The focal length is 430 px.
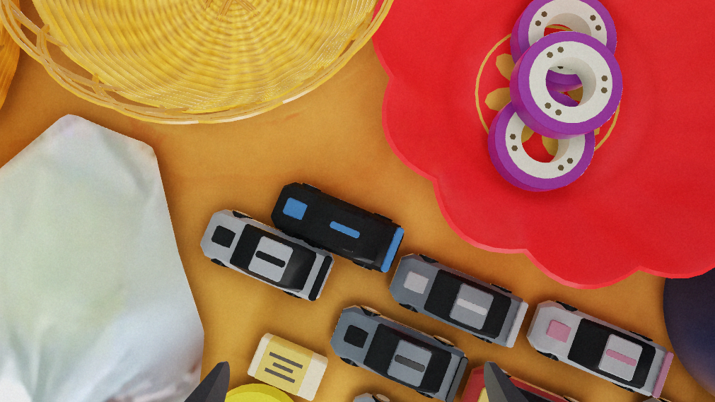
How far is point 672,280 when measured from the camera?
22.3 centimetres

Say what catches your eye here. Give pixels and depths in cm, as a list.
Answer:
- toy car [620, 359]: 20.6 cm
- eraser [283, 371]: 21.5 cm
- round yellow basket [170, 66]: 23.2 cm
- purple tape roll [580, 147]: 21.9 cm

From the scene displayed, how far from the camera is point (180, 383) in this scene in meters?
0.20

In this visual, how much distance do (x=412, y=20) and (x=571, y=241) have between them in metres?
0.13

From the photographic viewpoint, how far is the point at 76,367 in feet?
0.56

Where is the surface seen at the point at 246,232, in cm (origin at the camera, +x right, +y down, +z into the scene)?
(-5.6, 1.6, 21.7)

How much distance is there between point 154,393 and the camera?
0.620 feet

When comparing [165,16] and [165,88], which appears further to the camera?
[165,16]

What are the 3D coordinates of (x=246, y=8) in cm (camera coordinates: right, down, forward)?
(-6.1, -10.6, 23.6)

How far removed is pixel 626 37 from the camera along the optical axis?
9.23 inches

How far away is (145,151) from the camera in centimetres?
22.1

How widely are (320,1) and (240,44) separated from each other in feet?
0.17

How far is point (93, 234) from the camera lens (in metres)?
0.19

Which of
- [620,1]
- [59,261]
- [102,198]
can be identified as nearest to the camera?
[59,261]

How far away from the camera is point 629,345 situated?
0.678 feet

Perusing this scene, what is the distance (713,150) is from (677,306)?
0.260 ft

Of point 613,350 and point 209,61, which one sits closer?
point 613,350

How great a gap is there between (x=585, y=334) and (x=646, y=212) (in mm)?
67
